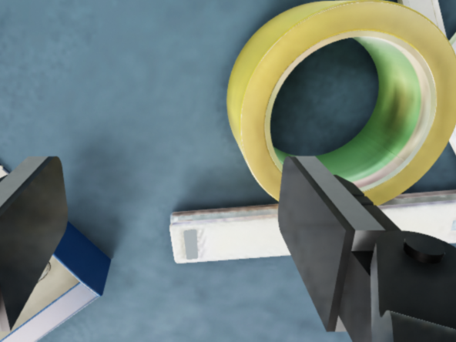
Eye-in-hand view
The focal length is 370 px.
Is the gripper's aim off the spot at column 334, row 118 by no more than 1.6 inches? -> no
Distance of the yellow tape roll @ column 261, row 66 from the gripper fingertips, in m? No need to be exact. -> 0.09 metres
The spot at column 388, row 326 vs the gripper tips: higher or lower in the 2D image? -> lower
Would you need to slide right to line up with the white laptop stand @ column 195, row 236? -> yes
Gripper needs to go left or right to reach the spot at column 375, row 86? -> right
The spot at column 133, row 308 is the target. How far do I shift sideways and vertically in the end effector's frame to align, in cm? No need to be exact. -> 3 centimetres to the left, then 17 centimetres down
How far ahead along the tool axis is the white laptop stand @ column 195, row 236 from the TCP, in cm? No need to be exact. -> 11 centimetres
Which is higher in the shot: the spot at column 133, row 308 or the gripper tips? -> the gripper tips
